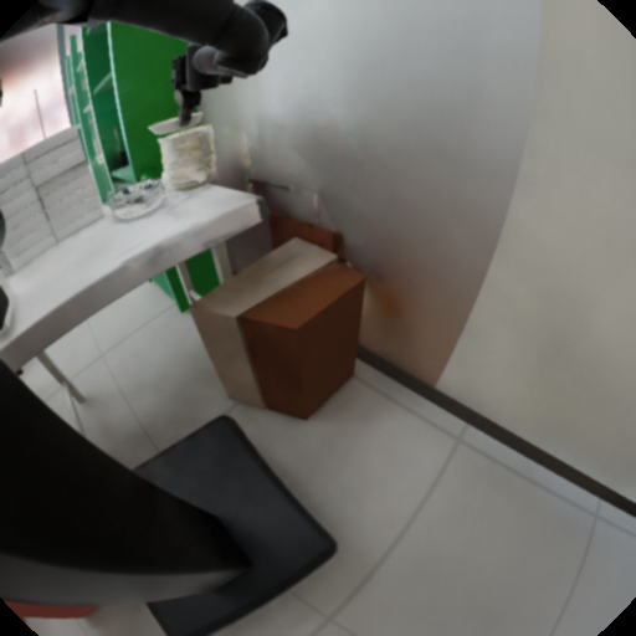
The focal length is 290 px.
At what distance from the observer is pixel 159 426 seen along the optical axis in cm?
103.0

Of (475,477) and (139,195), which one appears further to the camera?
(475,477)

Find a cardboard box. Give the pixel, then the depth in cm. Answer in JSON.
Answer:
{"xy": [240, 383], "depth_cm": 101.2}

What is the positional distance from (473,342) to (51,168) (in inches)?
57.30

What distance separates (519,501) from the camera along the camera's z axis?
0.76 m

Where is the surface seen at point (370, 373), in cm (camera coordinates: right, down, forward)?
(22.8, 23.9, 123.2)

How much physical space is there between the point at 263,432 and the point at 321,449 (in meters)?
0.23

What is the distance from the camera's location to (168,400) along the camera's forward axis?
1124 mm

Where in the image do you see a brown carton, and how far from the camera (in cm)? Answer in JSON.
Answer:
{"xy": [322, 338], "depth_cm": 84.7}

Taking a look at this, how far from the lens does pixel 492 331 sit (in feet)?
2.51

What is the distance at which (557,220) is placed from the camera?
0.48 metres

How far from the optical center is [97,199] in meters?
0.73

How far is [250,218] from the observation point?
74.1cm

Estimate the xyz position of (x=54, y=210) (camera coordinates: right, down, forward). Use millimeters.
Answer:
(-853, -347, 622)

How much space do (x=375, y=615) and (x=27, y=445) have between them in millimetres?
990

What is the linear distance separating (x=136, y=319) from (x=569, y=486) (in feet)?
7.71

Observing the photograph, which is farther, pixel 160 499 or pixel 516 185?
pixel 516 185

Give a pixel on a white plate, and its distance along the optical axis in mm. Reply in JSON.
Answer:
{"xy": [175, 123], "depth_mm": 657}

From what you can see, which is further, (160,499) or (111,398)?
(111,398)

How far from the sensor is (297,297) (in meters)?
0.81
